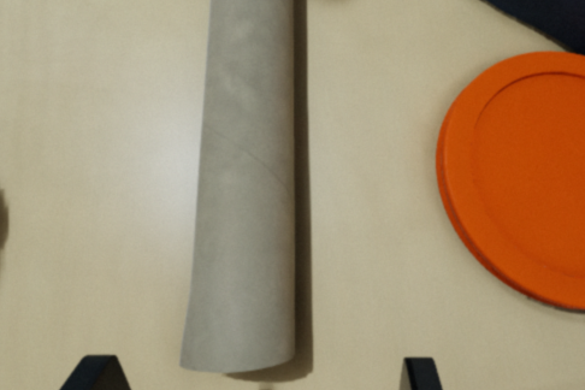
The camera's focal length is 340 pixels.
Please estimate how far the cardboard tube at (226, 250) lies ahead of the gripper tips along its pointing axis.
5.1 centimetres.

Is the round disc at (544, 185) positioned to the left or right of the gripper in this frame?
Right.

Robot self-check: advance 6 centimetres in gripper direction; still short of the round disc?
Yes.

In this camera frame, is the surface at (437, 51) above or below where the gripper is pointing, i.e. should it move up or down?
Up.

how far is the hand from the surface at (37, 184) at the finger tips
17.8 centimetres.

Estimate how much forward motion is left before the fingertips come level with the surface at (377, 224).
10.2 centimetres.

